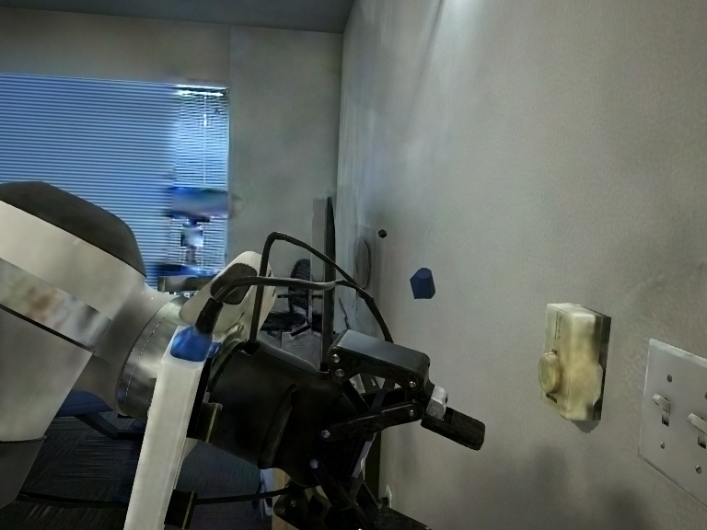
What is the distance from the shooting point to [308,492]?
39.8cm

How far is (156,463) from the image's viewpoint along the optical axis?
11.51 inches

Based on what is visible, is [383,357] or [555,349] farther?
[555,349]

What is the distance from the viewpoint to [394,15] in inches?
78.17

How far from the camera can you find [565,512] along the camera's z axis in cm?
68.7

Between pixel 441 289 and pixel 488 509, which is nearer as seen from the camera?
pixel 488 509

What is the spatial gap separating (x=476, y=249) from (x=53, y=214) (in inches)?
32.89

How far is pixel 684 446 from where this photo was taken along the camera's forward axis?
0.48 meters

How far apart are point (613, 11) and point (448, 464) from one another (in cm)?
88.1

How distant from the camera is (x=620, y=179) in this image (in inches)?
23.42

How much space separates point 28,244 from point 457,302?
942mm

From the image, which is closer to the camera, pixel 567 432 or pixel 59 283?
pixel 59 283

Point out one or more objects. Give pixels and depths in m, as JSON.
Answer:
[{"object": "thermostat dial", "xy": [545, 364], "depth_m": 0.643}]

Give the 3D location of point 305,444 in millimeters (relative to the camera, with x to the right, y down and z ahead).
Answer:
(-31, 116, 373)

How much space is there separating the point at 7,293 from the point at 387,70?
1984mm

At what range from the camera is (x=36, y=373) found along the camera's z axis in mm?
286

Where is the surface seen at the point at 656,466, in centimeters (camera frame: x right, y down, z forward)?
(26.9, 17.9, 51.4)

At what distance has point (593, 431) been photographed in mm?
630
